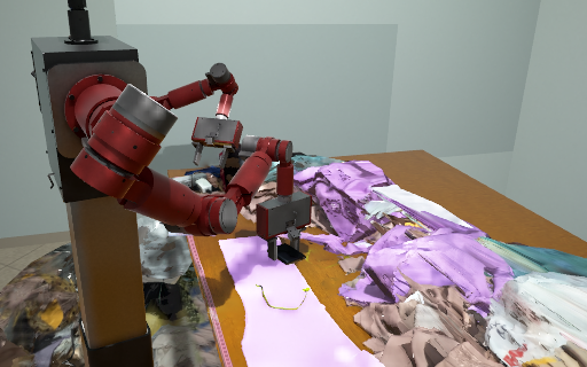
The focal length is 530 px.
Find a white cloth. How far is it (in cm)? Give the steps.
Pixel: (405, 195)
Endpoints: (381, 186), (473, 227)
Span in the image = sqrt((473 - 381)**2 + (227 - 186)**2) = 101 px
Real span ~ 29.1 cm
Distance = focal length * real span / span in the image = 530 * 29.1 / 101 = 152.7 cm
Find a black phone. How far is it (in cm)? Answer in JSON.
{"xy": [295, 255], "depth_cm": 138.1}
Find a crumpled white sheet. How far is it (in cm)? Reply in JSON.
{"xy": [539, 332], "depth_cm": 95.4}
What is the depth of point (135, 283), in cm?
134.8
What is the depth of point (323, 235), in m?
1.523
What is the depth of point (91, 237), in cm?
125.0
